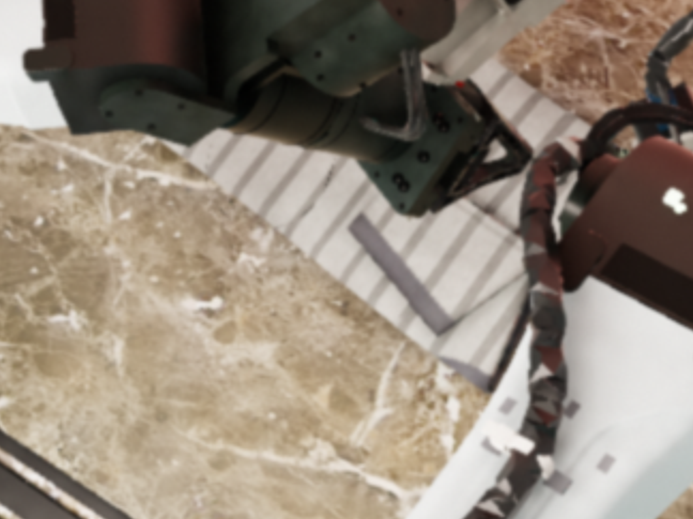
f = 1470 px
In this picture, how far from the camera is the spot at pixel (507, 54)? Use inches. 37.3 inches
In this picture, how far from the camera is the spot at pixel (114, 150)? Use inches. 41.2 inches
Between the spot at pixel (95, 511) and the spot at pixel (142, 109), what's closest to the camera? the spot at pixel (142, 109)
